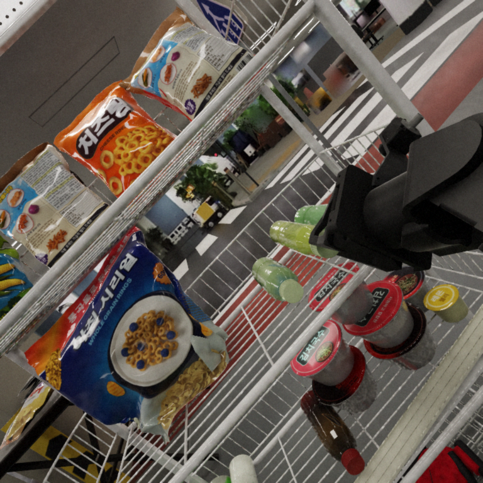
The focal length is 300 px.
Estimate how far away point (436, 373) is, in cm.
48.4
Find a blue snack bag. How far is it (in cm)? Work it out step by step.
Pixel: (145, 338)
Opposite edges: (84, 411), (185, 293)
Size in the image = sqrt((185 - 84)**2 + (411 - 293)**2) = 155 px
Real size ~ 24.0 cm
Distance from the camera = focal length * real size / size in the image = 300 * 24.0 / 155 = 46.5 cm
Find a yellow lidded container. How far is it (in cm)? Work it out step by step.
Pixel: (448, 299)
Opposite edges: (438, 315), (457, 289)
Size in the image = sqrt((457 - 438)**2 + (315 - 289)**2) = 32 px
Real size ~ 5.7 cm
Distance from the camera = focal length * real size / size in the image = 300 * 5.7 / 32 = 53.4 cm
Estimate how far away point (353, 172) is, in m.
0.26
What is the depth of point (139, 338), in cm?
44.8
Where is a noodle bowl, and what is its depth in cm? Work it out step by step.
Pixel: (390, 309)
Opposite edges: (368, 341), (401, 289)
Size in the image = sqrt((401 - 368)**2 + (341 - 289)**2) = 62 px
Real size ~ 10.4 cm
Distance from the camera = focal length * real size / size in the image = 300 * 10.4 / 62 = 50.3 cm
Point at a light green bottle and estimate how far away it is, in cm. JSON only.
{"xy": [297, 238], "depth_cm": 37.8}
